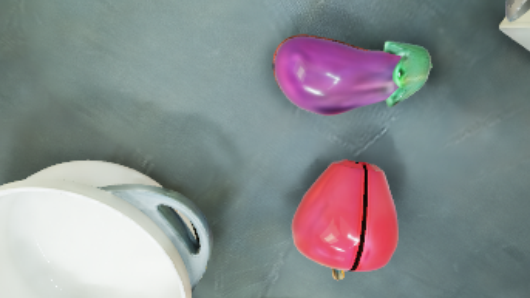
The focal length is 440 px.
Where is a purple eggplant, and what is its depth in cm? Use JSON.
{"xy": [340, 73], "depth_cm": 18.9}
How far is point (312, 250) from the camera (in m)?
0.21
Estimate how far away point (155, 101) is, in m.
0.23
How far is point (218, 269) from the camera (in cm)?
26.6
